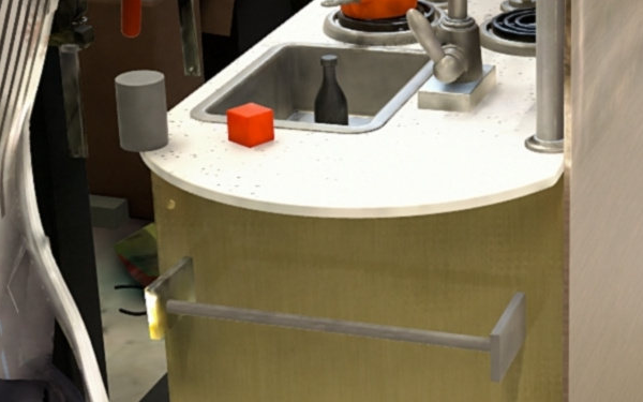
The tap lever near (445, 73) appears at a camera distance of 5.4 feet.
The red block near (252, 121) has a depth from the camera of 5.2 feet.
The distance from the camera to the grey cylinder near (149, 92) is 5.2 feet.
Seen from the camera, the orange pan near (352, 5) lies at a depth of 6.2 feet.
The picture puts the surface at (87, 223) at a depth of 6.5 feet.
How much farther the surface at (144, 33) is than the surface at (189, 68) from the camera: 2.7 feet.
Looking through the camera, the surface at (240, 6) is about 10.3 feet away.
